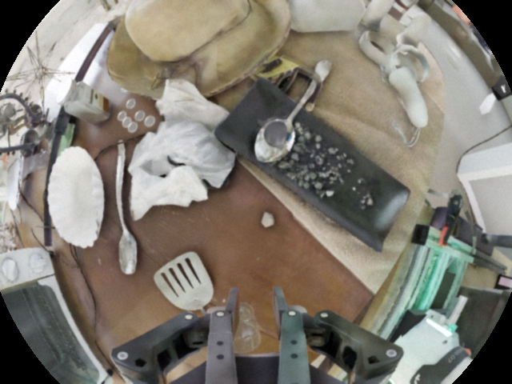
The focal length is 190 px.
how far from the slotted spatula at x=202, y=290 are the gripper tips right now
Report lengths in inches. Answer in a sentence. Distance from the claw tips to the slotted spatula at x=202, y=290 is estimated at 4.9 inches.
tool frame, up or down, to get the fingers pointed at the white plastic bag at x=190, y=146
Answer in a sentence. For pointing at the white plastic bag at x=190, y=146, the required vertical shift in the gripper's own frame is up.
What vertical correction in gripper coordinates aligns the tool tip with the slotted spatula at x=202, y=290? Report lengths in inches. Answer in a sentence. The gripper's vertical error to the slotted spatula at x=202, y=290, expressed in its own frame, is 1.9 inches down.
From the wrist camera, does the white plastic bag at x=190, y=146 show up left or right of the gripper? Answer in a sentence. To bring the tool in line with the white plastic bag at x=190, y=146, nudge it left.
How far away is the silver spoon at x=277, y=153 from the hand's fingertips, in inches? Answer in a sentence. The gap from the gripper tips to the silver spoon at x=277, y=153 is around 6.5 inches.
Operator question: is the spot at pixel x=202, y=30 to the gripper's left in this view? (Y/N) Y
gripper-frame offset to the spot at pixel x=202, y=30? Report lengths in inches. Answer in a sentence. Using the gripper's own axes, the move from the fingertips to the spot at pixel x=202, y=30 is 2.8 inches left, 11.7 inches up and 1.2 inches forward.
